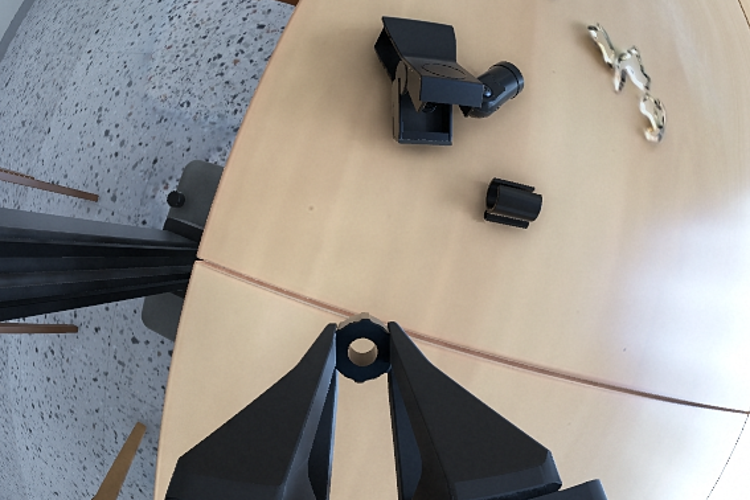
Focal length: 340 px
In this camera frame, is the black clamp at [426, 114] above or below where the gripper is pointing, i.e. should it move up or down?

up

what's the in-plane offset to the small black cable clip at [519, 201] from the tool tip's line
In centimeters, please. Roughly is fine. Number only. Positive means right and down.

(8, -3)

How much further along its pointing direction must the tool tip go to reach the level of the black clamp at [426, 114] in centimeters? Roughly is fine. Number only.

9

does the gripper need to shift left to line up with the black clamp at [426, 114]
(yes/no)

No

